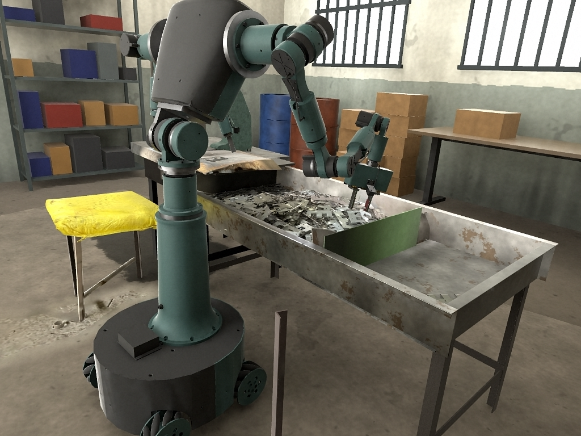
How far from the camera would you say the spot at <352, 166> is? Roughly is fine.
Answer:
112 centimeters.
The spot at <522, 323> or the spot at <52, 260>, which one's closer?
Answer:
The spot at <522, 323>.
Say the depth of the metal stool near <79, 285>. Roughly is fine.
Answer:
183 centimeters.
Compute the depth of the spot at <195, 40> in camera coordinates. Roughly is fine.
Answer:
109 centimeters.
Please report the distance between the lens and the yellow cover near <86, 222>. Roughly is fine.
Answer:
173 centimeters.
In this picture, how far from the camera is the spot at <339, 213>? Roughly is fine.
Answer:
160 centimeters.
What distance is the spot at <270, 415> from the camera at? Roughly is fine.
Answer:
141 centimeters.
